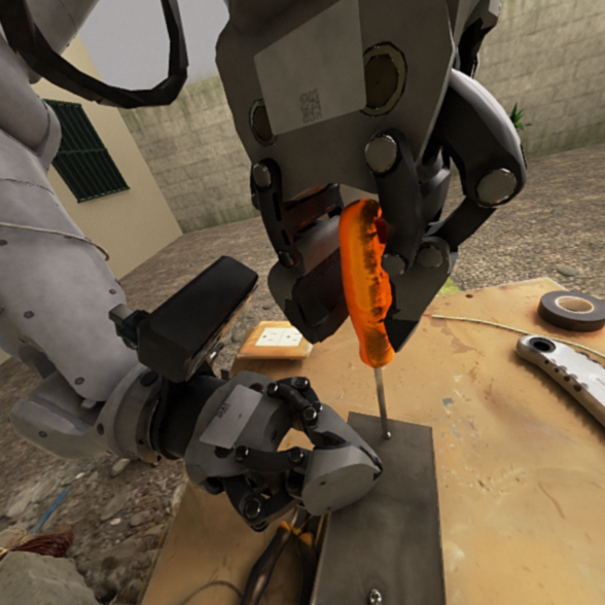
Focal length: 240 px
- distance from camera to the black tape roll at (591, 314)? Give it in centimetres.
= 25.6
- In three-dimensional space, how far apart are the double outlet at (293, 343) and the black tape roll at (591, 314)? Give it in centimetres.
= 34.6
- Find the distance between the double outlet at (293, 343) and the camera. Give it in centimetres.
= 33.2
- Can you tell if the black handled pliers at (310, 531) is closer to the camera than pixel (398, 597)? (Y/N)
= N
- How much further away from here is pixel (244, 371) than pixel (310, 325)? Give it in centimetres.
= 10.0
- Estimate the distance that separates pixel (244, 371) and the black handled pliers at (310, 531). Give it in centimetres.
= 12.7
- What's the camera depth reading for pixel (426, 268)? Give it in centimetres.
= 7.5
